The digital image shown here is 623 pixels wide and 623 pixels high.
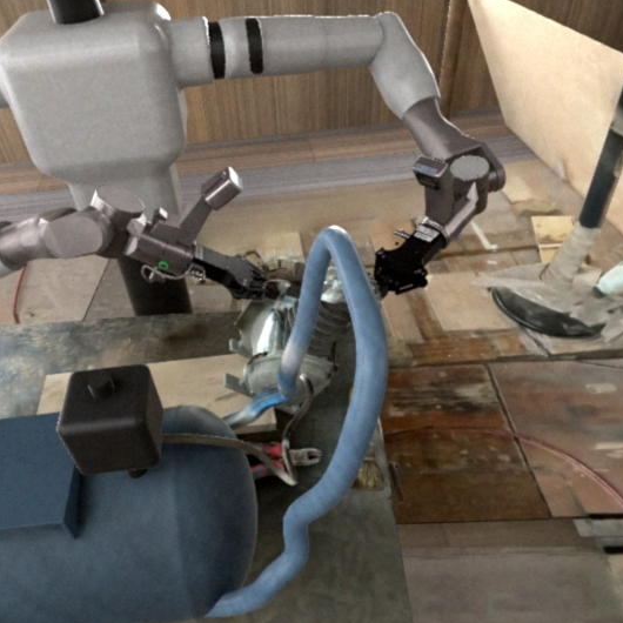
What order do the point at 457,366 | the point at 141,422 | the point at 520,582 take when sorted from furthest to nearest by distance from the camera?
1. the point at 457,366
2. the point at 520,582
3. the point at 141,422

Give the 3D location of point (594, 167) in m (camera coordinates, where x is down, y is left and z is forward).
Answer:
(-0.602, -1.163, 2.373)

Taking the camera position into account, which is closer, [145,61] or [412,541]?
[145,61]

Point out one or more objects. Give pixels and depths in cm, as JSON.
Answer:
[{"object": "blue air compressor", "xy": [28, 522], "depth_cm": 45.5}, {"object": "wrapped pole stand", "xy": [561, 309], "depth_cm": 205.4}]

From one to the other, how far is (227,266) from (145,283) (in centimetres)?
36.1

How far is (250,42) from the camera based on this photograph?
81.8 cm

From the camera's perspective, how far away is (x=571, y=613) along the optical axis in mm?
1358

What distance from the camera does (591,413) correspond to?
177.6 cm

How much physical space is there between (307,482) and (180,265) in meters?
0.367

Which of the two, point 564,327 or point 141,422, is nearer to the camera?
point 141,422

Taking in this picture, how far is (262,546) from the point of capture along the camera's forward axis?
2.443 feet

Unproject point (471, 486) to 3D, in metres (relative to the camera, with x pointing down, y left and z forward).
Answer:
(0.488, -0.443, 1.595)

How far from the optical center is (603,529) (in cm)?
151.3

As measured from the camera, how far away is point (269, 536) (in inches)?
29.68

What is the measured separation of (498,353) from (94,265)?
5.738ft

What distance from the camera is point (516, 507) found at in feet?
5.091

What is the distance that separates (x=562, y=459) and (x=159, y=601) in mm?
1443

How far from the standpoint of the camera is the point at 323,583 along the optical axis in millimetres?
711
